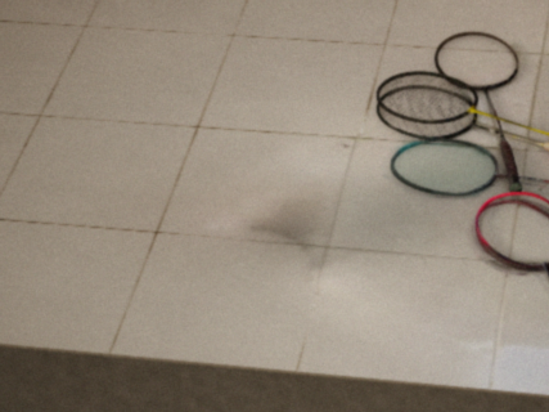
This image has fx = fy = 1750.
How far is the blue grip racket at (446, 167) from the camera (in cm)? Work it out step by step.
Physical size: about 24.8 cm
Edge pixels: (390, 167), (498, 167)
Size in the image = 498 - 390 = 108 px
Distance from the camera = focal length * physical size / size in the image = 1750 * 24.8 / 108 = 401.9 cm
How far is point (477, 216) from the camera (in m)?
3.881
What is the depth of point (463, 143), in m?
4.105
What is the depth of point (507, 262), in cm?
377.7
